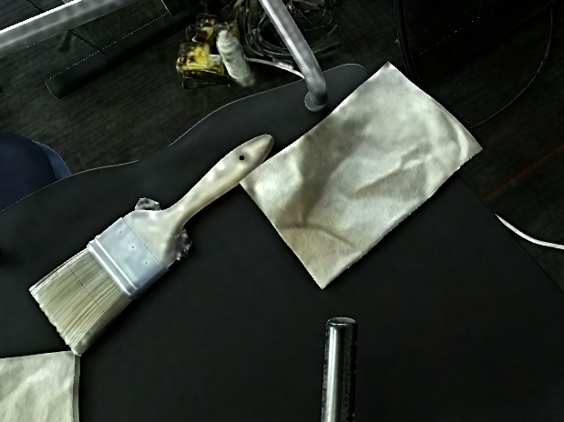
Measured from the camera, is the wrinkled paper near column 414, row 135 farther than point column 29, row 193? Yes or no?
no
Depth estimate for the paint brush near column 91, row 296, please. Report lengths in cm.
approx. 34.4 centimetres
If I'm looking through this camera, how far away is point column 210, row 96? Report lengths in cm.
approx. 129.0 centimetres
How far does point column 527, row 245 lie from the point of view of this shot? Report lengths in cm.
approx. 95.9 centimetres
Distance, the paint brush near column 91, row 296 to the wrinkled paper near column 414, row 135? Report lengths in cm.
approx. 26.1 centimetres
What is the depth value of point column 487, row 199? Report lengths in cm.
approx. 101.8 centimetres
